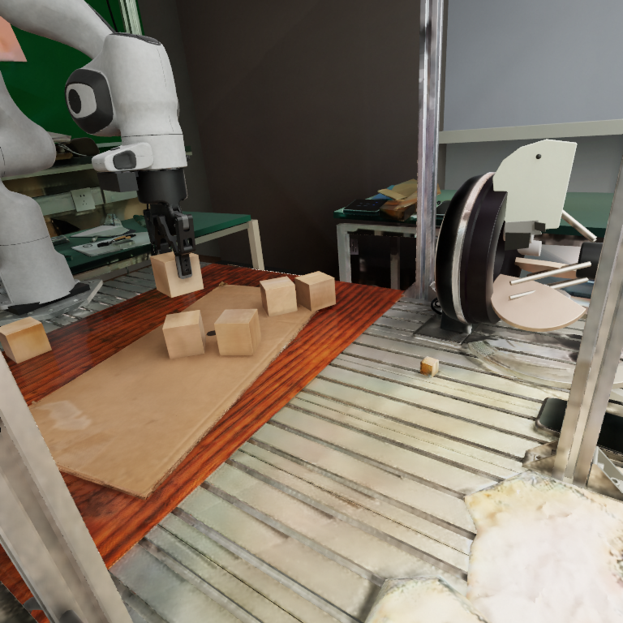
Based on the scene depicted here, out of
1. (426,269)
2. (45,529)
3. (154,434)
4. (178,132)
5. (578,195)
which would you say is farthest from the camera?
(578,195)

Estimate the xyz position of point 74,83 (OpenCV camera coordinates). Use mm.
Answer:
(-337, -324, 599)

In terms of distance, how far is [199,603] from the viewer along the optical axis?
35.1cm

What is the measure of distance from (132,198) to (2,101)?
135.3cm

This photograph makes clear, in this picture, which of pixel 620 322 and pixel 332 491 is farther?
pixel 332 491

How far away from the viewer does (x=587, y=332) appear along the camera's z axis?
36.4cm

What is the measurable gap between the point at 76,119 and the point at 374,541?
681 mm

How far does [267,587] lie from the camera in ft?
1.17

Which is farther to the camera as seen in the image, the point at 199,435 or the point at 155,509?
the point at 199,435

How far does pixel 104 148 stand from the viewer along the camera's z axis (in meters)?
2.01

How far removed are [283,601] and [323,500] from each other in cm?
10.6

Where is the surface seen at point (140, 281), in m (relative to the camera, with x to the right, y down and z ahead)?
(-0.472, -0.084, 1.166)

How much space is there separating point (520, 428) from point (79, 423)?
571 millimetres

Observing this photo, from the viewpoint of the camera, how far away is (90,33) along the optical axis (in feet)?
2.29

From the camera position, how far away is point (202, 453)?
1.686 ft

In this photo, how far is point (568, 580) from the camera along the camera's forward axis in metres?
0.34

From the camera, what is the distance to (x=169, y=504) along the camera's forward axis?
44.6 centimetres
